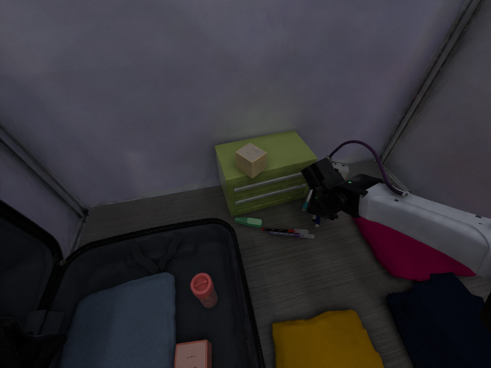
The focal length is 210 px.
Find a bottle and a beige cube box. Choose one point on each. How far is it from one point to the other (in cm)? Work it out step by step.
Bottle: pixel (205, 301), depth: about 45.8 cm
Beige cube box: pixel (251, 156), depth: about 53.8 cm
Offset across the image: about 34.4 cm
Depth offset = 53.8 - 45.8 = 8.0 cm
Distance = sqrt(offset across the image^2 + depth offset^2) = sqrt(34.4^2 + 8.0^2) = 35.3 cm
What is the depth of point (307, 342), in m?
0.444
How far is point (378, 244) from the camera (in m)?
0.591
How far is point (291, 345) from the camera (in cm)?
44.2
